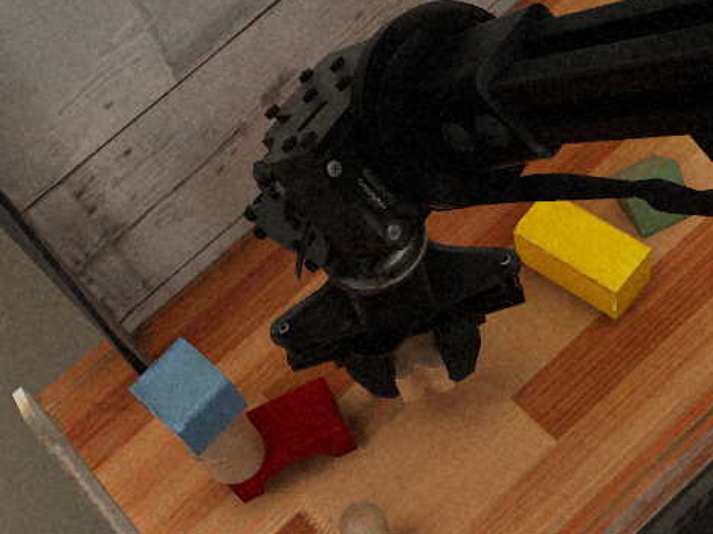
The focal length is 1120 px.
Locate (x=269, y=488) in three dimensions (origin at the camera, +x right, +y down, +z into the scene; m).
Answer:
(-0.042, 0.106, 0.532)

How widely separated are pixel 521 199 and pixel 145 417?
30.6cm

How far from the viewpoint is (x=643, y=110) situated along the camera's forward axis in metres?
0.208

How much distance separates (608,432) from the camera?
510 millimetres

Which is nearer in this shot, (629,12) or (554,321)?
(629,12)

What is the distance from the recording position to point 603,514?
1.616 feet

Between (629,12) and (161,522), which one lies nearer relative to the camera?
(629,12)

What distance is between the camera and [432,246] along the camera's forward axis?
0.449 meters

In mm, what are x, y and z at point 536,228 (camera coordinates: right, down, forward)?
(86, -18, 537)

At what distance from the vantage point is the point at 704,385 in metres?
0.512

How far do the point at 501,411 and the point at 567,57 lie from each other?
32.8cm

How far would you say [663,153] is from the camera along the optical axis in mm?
576

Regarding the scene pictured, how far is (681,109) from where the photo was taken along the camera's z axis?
0.198 metres

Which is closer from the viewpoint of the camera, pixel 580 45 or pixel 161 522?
pixel 580 45

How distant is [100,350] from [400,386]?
0.620 ft

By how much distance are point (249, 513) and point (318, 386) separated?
70 millimetres

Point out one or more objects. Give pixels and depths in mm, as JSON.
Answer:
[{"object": "yellow block", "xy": [616, 276], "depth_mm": 516}, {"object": "red block", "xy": [322, 427], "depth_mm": 509}, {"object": "blue cube", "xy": [203, 411], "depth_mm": 428}, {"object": "wooden cylinder", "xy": [234, 469], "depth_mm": 490}]

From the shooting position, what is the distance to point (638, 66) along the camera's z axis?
0.195 metres
